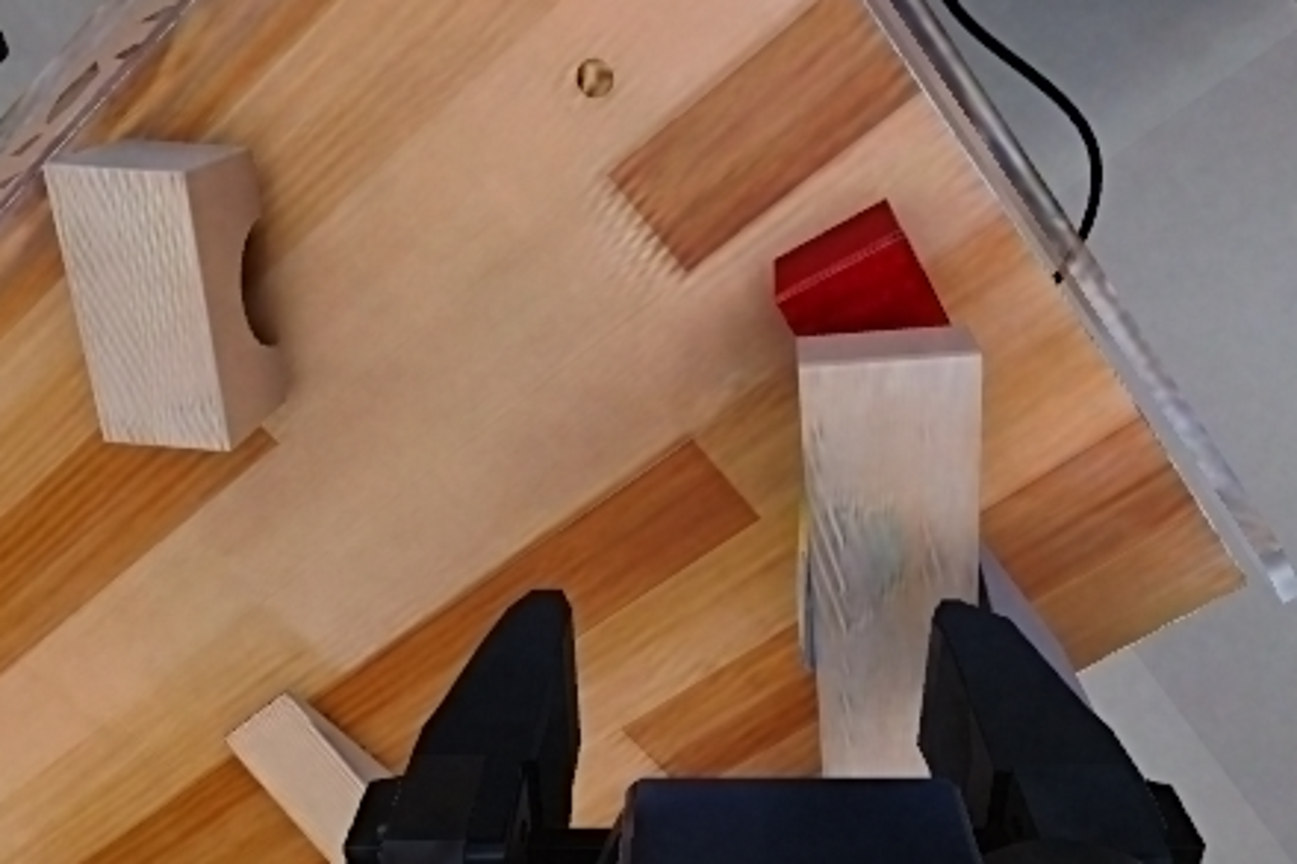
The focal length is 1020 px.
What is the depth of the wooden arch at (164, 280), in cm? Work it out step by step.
Physical span: about 6.5 cm
Edge pixels: (145, 142), (188, 447)
Apparent span = sqrt((188 - 145)^2 + (447 - 142)^2) = 308 px
Distance from the camera = focal length * physical span / apparent span = 1020 * 6.5 / 308 = 21.5 cm
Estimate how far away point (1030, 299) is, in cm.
22.8
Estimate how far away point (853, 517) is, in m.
0.17
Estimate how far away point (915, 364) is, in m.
0.16
